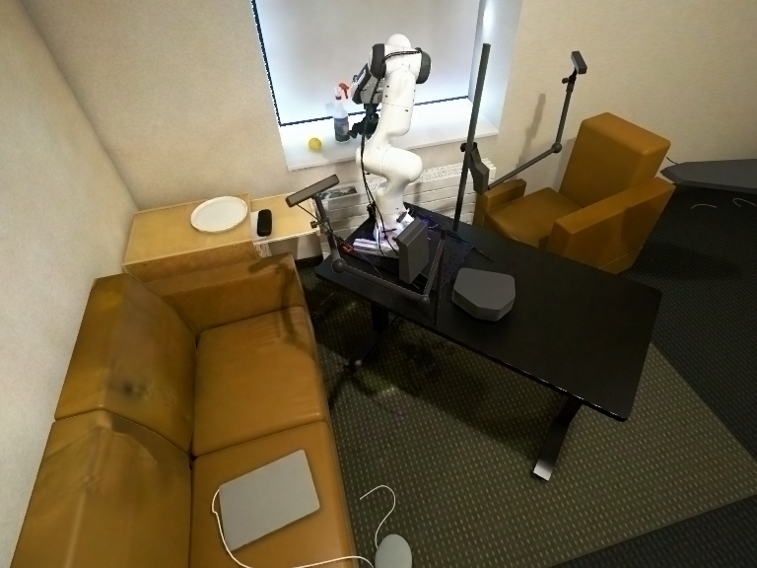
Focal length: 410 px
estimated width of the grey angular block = 0.7 feet.
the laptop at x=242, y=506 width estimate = 0.7 feet.
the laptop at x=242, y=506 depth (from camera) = 4.4 feet.
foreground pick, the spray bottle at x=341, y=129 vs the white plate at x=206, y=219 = The white plate.
